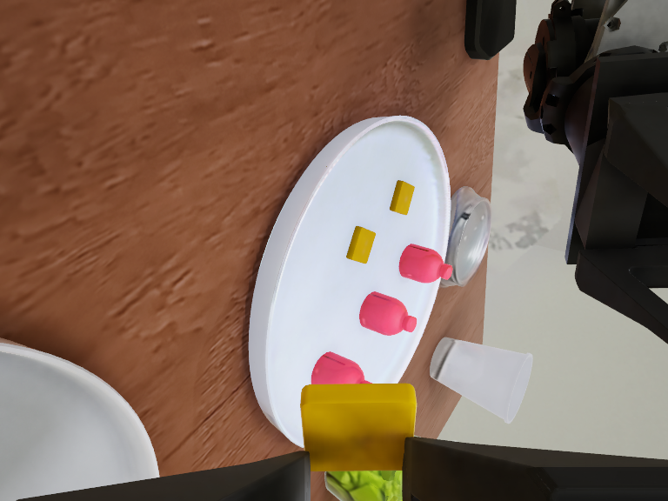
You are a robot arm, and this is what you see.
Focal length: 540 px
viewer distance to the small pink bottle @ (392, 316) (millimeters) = 382
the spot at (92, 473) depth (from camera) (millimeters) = 230
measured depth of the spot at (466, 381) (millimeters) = 562
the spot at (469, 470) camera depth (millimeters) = 63
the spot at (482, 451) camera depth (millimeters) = 64
